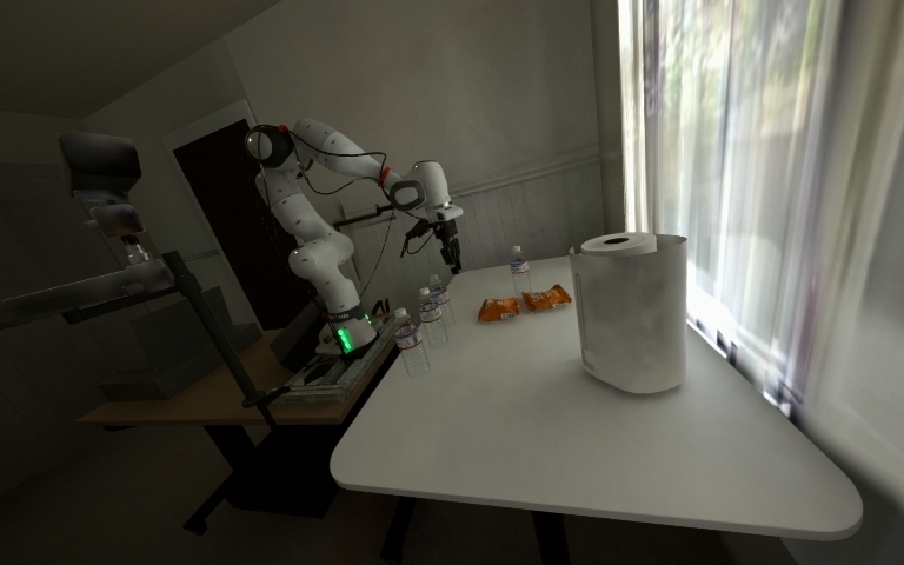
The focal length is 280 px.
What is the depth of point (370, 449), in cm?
56.8
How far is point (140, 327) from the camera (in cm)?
104.5
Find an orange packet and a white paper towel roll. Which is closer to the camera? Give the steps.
Orange packet: pixel (502, 307), depth ≈ 94.4 cm
White paper towel roll: pixel (644, 350), depth ≈ 49.0 cm
Compare the depths: 49.0 < 94.4
Closer: white paper towel roll
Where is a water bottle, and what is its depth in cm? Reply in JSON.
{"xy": [416, 363], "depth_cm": 72.4}
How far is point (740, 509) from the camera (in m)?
0.346
